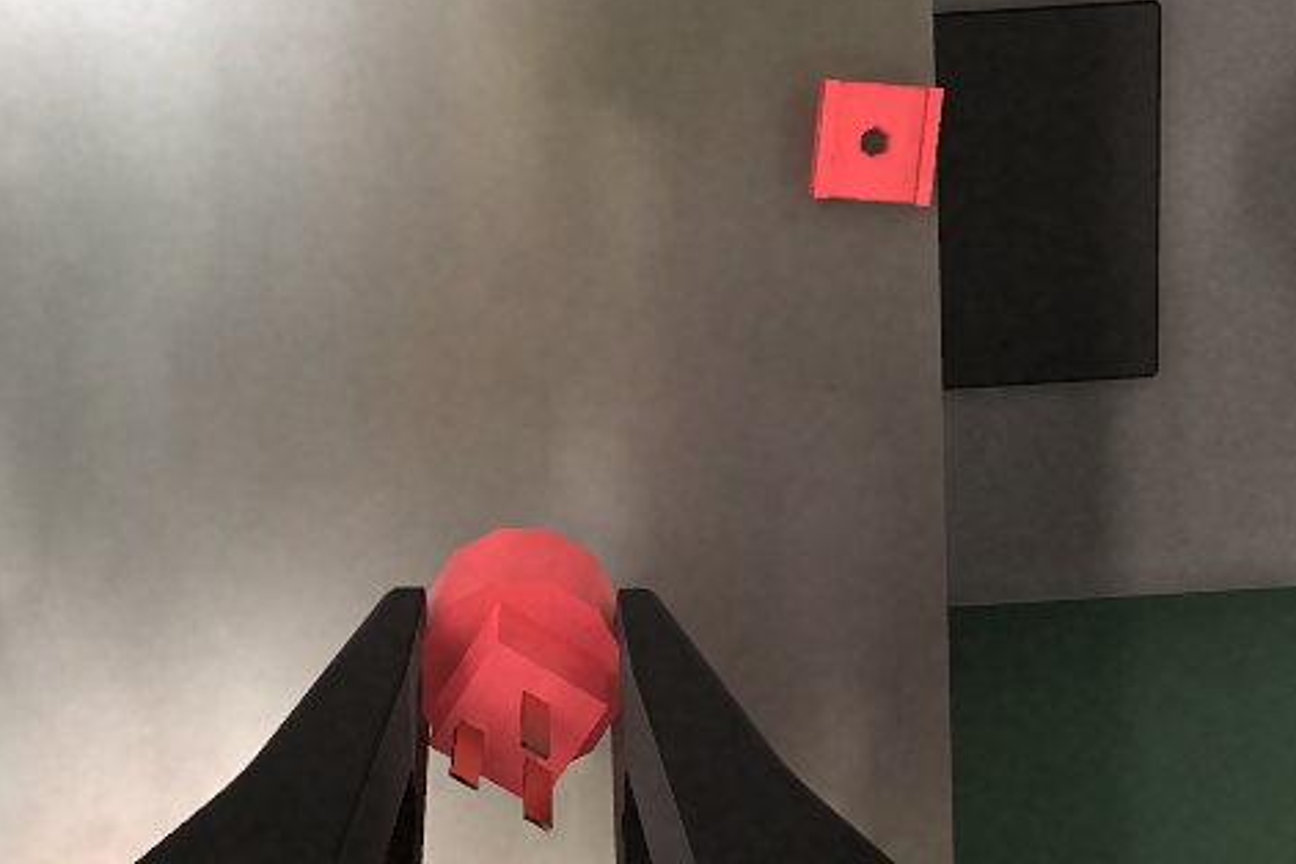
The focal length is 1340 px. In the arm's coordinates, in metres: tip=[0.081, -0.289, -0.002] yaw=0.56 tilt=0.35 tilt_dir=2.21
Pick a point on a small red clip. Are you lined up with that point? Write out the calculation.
Small red clip: at (876, 103)
Spot straight below the gripper: (536, 476)
Gap right in the picture: about 0.039 m
Gap up in the picture: about 0.047 m
Picture right, in the arm's axes = (cos(yaw), sin(yaw)) = (cos(0.56), sin(0.56)) = (0.847, 0.531)
Picture up, in the arm's axes = (-sin(yaw), cos(yaw)) = (-0.531, 0.847)
Move = gap right * picture right + gap up * picture up = 0.039 * (0.847, 0.531) + 0.047 * (-0.531, 0.847) = (0.008, 0.061) m
Goal = tip + move = (0.081, -0.289) + (0.008, 0.061) = (0.089, -0.228) m
Length of the move = sqrt(0.008^2 + 0.061^2) = 0.062 m
Lined up (within 0.02 m)? 0.062 >= 0.02, so no
